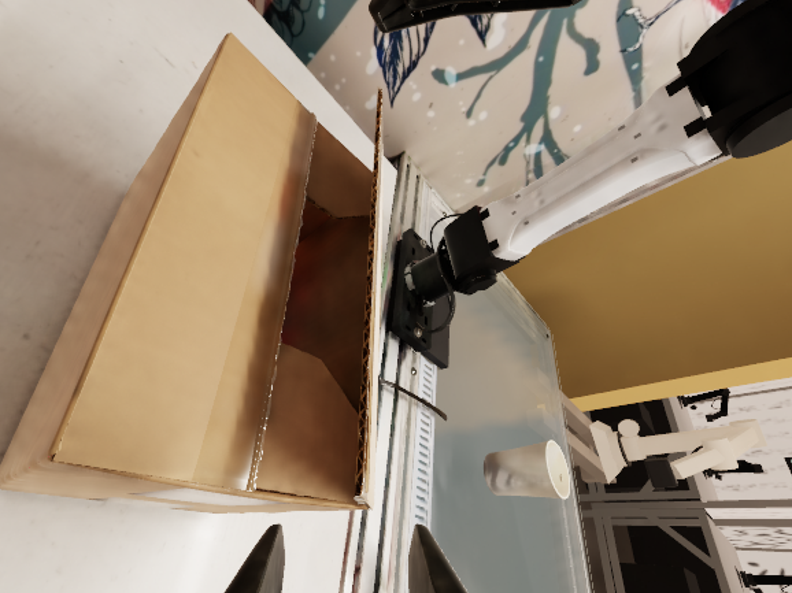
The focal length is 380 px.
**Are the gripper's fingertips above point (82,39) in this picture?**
no

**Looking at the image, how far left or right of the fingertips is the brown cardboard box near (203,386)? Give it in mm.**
left: 54

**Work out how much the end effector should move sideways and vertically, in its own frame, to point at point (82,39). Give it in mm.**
left: 227 / up: 180

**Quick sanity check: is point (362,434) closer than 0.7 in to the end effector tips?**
no

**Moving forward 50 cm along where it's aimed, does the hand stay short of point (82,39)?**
no

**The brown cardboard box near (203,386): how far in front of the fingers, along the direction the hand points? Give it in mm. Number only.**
55

